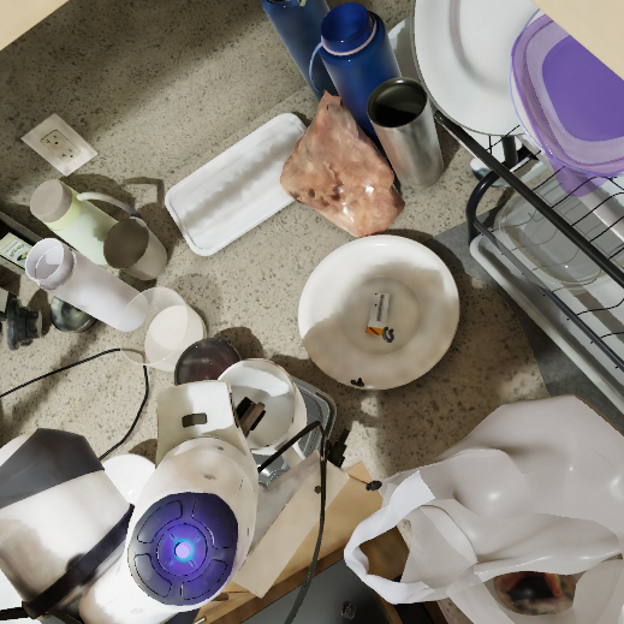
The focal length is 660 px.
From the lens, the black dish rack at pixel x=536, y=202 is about 0.605 m away.
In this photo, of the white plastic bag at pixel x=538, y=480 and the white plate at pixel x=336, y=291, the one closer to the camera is the white plastic bag.
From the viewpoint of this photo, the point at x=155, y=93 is 1.031 m away.
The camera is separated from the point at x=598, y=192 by 0.671 m.
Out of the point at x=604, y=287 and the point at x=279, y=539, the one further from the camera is the point at x=604, y=287.
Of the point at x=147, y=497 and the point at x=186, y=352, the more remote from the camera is the point at x=186, y=352.
